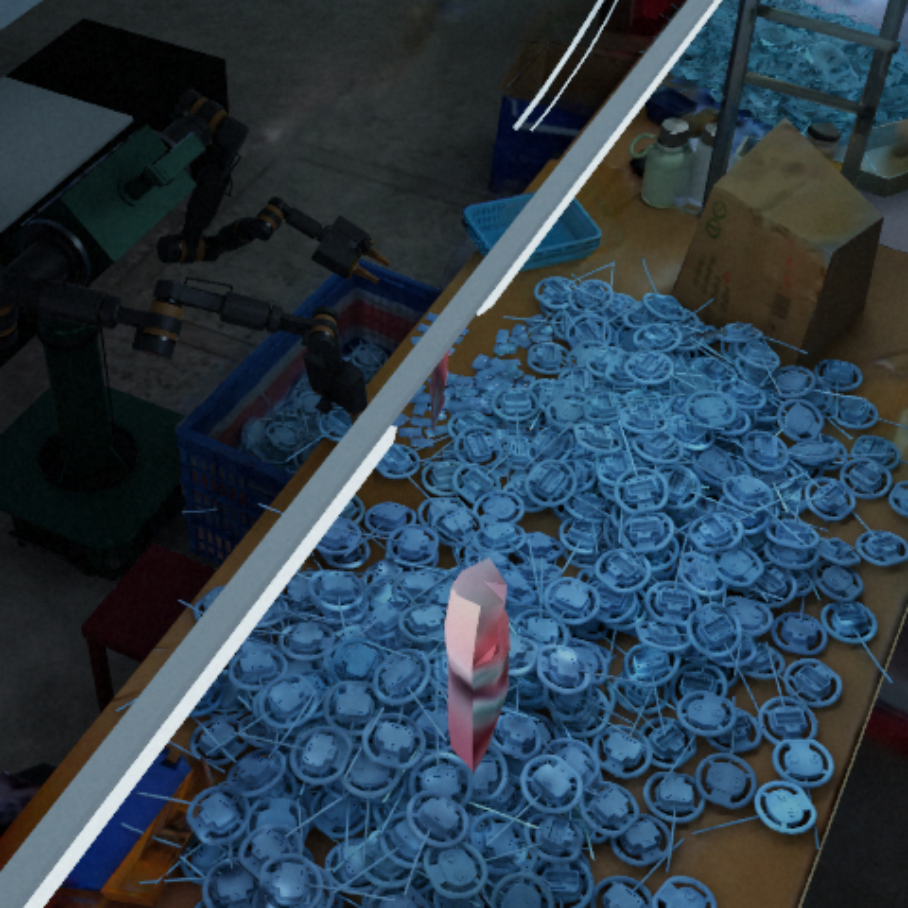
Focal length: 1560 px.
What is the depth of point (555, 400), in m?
3.242
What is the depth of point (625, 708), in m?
2.815
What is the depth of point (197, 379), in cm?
458.2
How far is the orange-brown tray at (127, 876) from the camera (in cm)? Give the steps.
Real span ≈ 8.1 cm
Edge pixels: (136, 843), (175, 872)
Apparent span = √((175 - 136)² + (872 - 843)²) = 49 px
Depth = focal length × real span / apparent span = 1560 × 8.1 / 49 = 257.9 cm
